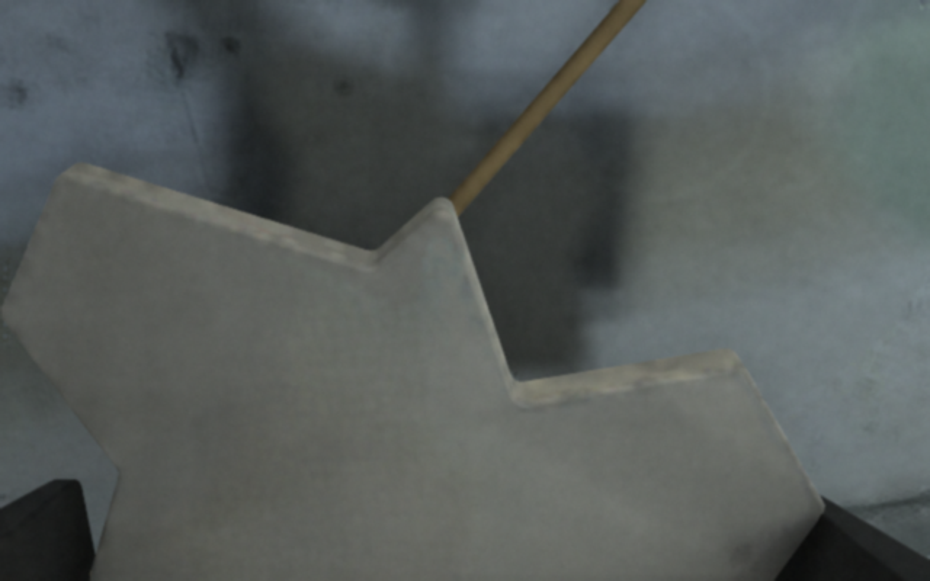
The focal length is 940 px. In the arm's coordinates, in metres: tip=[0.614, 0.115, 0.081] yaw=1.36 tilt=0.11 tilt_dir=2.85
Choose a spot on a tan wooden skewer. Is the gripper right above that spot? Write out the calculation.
Tan wooden skewer: at (507, 144)
Spot straight below the gripper: (437, 321)
Gap right in the image ≈ 0.010 m
Gap up in the image ≈ 0.033 m
Image right, in the arm's axes = (cos(yaw), sin(yaw)) = (cos(1.36), sin(1.36)) = (0.209, 0.978)
Image up, in the arm's axes = (-sin(yaw), cos(yaw)) = (-0.978, 0.209)
Move = gap right × image right + gap up × image up = 0.010 × (0.209, 0.978) + 0.033 × (-0.978, 0.209) = (-0.030, 0.017) m
Goal = tip + move = (0.614, 0.115) + (-0.030, 0.017) = (0.584, 0.132) m
Length of the move = √((-0.030)² + 0.017²) = 0.034 m
Lined up (within 0.02 m)? 0.034 ≥ 0.02, so no
